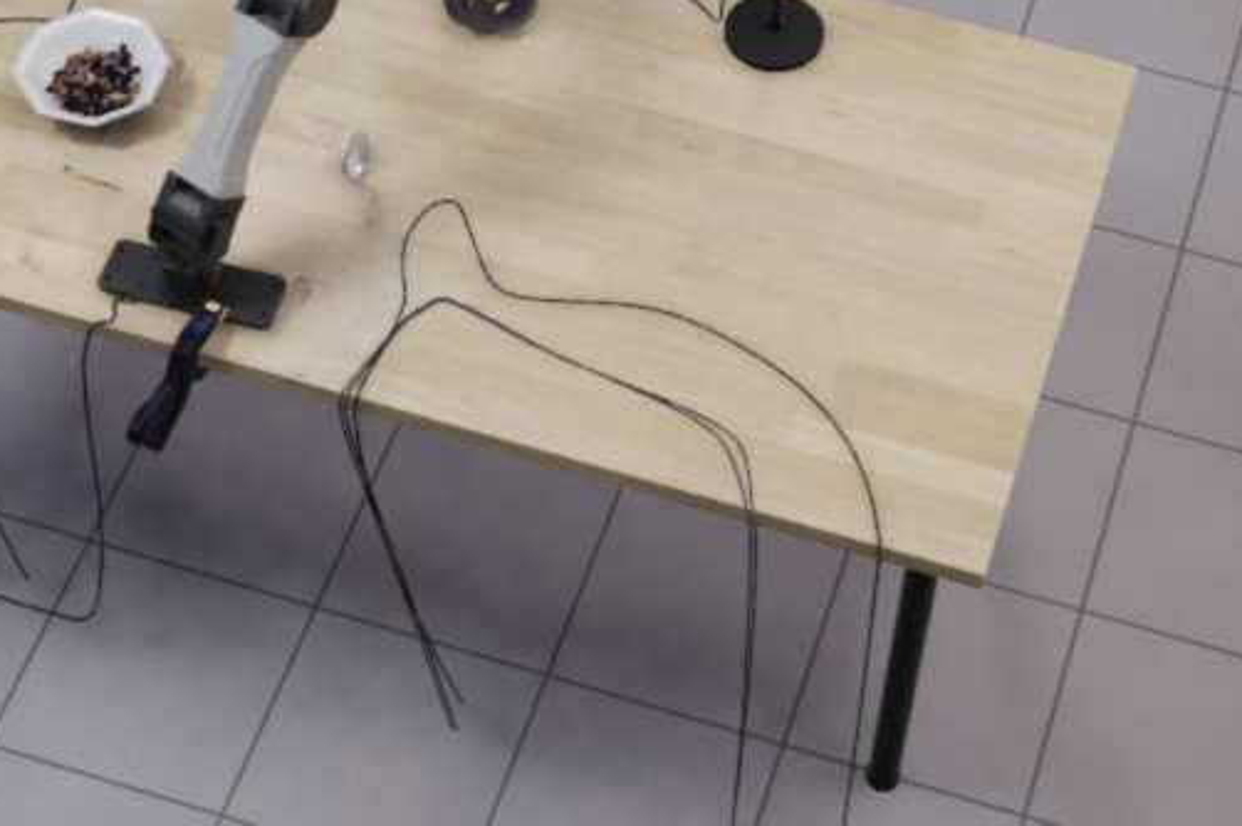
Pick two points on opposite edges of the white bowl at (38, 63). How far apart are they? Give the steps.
Actual size ≈ 16.7 cm
Opposite edges: (24, 93), (159, 39)
Size in the image = √((159 - 24)² + (93 - 39)²) = 145 px
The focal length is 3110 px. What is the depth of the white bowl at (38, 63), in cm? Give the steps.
Distance = focal length × actual size / size in the image = 3110 × 16.7 / 145 = 358.2 cm
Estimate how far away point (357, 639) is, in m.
4.051
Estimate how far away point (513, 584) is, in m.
4.112
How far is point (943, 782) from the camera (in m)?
3.972
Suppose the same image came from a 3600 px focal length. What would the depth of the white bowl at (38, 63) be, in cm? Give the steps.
Distance = focal length × actual size / size in the image = 3600 × 16.7 / 145 = 414.6 cm
